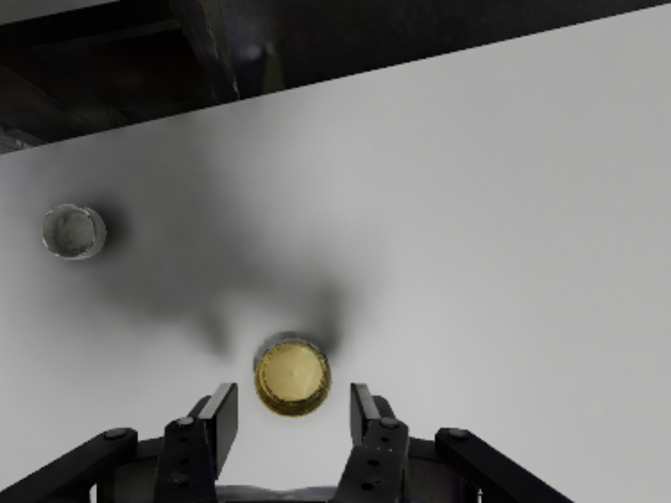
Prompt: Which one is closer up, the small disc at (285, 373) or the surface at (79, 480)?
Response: surface at (79, 480)

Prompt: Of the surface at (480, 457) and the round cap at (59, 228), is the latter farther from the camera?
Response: Yes.

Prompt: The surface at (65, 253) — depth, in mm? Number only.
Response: 181

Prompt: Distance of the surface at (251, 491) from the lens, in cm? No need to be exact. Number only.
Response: 8

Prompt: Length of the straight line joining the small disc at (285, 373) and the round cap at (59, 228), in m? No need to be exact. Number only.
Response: 0.14

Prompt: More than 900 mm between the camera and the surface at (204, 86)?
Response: No.

